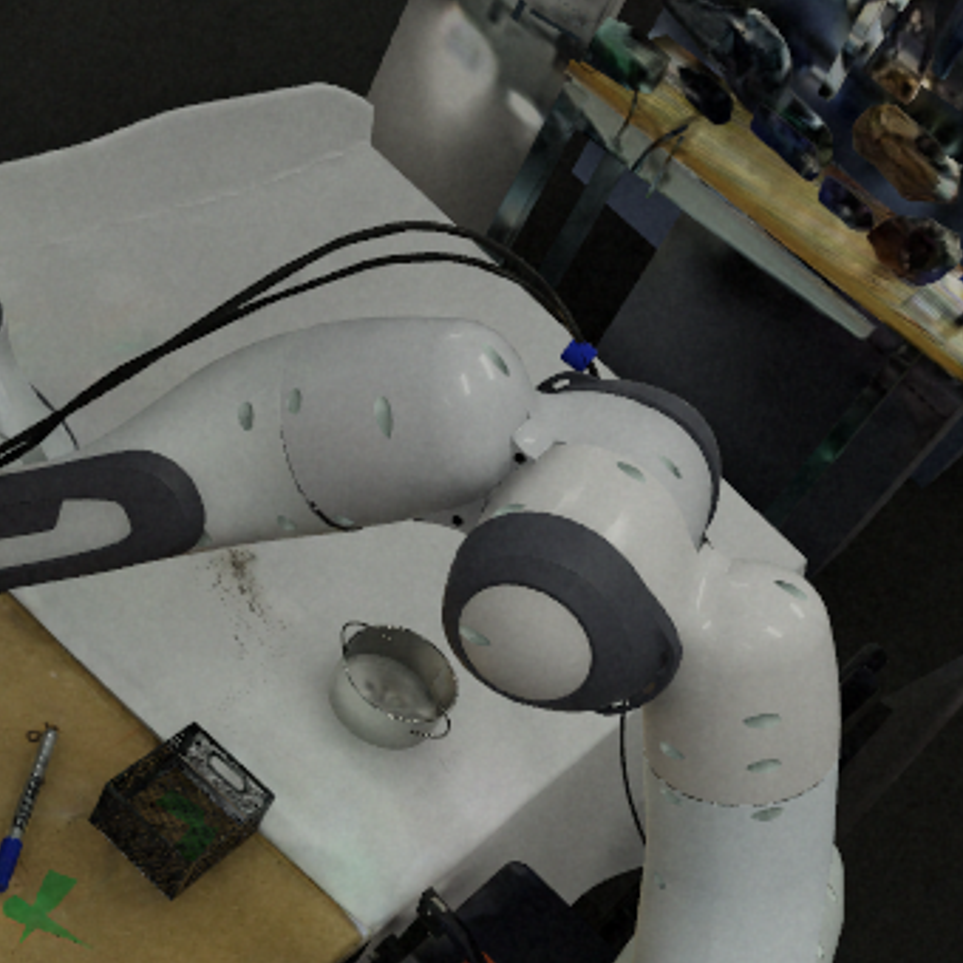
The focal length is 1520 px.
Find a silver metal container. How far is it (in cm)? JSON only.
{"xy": [386, 695], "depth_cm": 152.8}
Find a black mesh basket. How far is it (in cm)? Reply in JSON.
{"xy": [213, 853], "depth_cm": 127.8}
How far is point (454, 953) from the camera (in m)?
1.366
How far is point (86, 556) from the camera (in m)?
0.803
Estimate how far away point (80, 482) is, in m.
0.782
